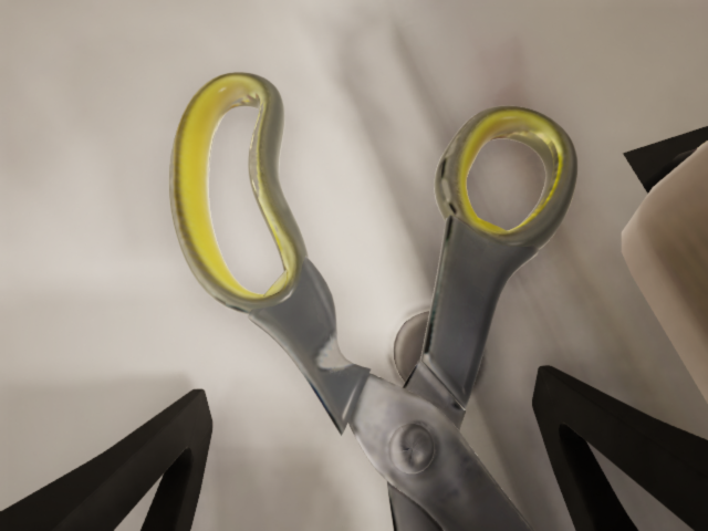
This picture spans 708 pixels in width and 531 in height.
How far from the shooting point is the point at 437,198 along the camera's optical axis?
5.24 inches

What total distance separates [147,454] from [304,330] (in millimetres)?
47

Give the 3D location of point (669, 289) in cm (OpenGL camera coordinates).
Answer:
(7.0, -0.5, -9.3)

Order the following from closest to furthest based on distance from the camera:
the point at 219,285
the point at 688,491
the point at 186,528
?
1. the point at 688,491
2. the point at 186,528
3. the point at 219,285

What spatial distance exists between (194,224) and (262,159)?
29mm

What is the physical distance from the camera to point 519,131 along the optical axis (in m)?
0.139

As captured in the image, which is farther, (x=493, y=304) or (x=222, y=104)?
(x=222, y=104)

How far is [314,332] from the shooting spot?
0.117 m

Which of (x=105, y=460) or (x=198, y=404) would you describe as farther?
(x=198, y=404)

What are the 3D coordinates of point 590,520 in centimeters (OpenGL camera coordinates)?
(5.1, -5.5, -9.0)

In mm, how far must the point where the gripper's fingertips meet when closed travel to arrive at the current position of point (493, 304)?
43

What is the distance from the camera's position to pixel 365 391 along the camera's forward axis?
0.115 metres

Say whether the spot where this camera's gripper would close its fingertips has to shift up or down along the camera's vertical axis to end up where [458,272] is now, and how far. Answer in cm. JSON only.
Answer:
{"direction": "up", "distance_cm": 3.3}

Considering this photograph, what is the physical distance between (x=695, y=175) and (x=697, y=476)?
0.173 feet

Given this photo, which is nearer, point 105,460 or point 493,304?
point 105,460

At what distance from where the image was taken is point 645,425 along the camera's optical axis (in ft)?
0.250

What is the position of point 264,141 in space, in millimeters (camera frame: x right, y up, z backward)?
(-28, 40, -135)

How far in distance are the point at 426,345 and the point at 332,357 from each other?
26 mm

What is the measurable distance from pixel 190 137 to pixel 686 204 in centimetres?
13.2

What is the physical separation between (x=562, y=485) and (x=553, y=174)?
0.088 metres

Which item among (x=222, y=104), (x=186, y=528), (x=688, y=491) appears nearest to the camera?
(x=688, y=491)

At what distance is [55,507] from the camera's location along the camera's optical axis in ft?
0.211

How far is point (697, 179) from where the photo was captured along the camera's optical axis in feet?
0.257

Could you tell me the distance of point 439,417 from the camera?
112mm

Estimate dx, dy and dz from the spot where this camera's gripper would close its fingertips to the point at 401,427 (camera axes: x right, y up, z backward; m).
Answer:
(0.008, -0.007, 0.004)

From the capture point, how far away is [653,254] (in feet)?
0.308

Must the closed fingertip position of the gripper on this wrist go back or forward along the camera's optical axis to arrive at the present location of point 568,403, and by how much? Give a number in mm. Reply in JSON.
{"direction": "back", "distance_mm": 19}
